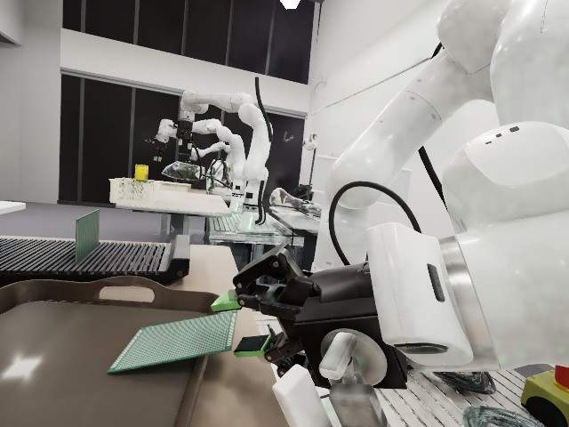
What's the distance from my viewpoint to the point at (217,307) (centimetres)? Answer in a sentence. It's 28.0 centimeters away.
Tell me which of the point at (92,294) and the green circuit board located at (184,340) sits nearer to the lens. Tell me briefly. The green circuit board located at (184,340), I think.
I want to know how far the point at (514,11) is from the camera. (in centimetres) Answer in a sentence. Its depth is about 36.3 centimeters.
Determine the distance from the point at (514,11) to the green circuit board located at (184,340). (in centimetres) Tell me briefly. Somewhere around 57.4 centimeters.
